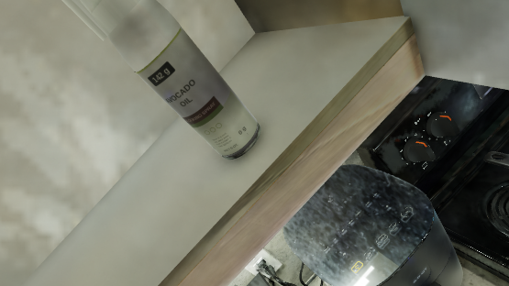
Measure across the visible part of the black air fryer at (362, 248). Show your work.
Real size: about 24.7 cm
Edges: (328, 285), (420, 189)
Apparent size = sqrt((420 - 328)^2 + (285 - 189)^2) = 133 px
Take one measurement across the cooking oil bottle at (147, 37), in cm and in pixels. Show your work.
Real size: about 5.1 cm
Edges: (124, 61), (171, 13)
Apparent size = sqrt((171 - 124)^2 + (61 - 13)^2) = 67 px
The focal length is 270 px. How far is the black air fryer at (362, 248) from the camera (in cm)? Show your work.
Depth = focal length * real size / apparent size = 270 * 24.7 / 133 = 50.1 cm
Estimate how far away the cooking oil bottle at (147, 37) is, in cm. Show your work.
Depth = focal length * real size / apparent size = 270 * 5.1 / 67 = 20.6 cm
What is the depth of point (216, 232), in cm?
23.9
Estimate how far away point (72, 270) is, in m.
0.368
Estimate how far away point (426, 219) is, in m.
0.460
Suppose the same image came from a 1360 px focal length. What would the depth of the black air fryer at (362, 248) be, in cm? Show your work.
Depth = focal length * real size / apparent size = 1360 * 24.7 / 133 = 252.6 cm
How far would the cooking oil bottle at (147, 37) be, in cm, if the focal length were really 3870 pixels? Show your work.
Depth = focal length * real size / apparent size = 3870 * 5.1 / 67 = 294.6 cm
